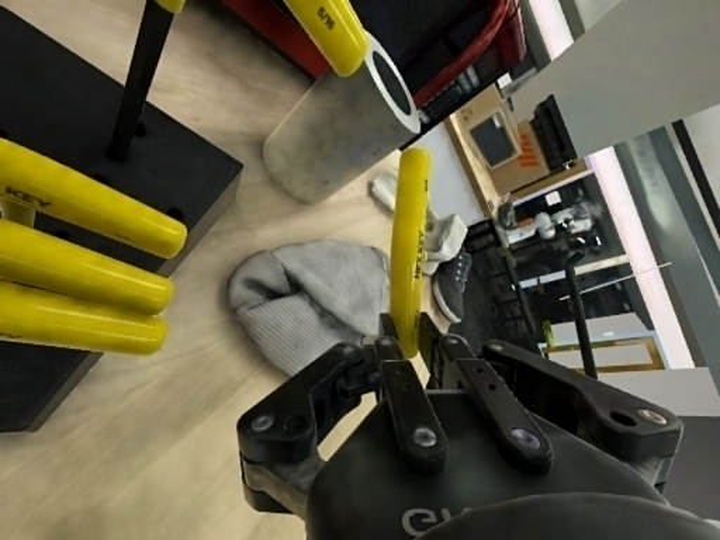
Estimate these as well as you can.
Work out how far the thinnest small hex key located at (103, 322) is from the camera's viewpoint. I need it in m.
0.075

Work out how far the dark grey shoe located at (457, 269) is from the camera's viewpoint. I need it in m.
0.517

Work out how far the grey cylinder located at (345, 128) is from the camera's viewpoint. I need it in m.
0.233

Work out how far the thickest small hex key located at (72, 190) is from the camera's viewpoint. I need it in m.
0.069

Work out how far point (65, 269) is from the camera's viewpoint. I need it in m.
0.067

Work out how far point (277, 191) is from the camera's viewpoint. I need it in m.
0.294

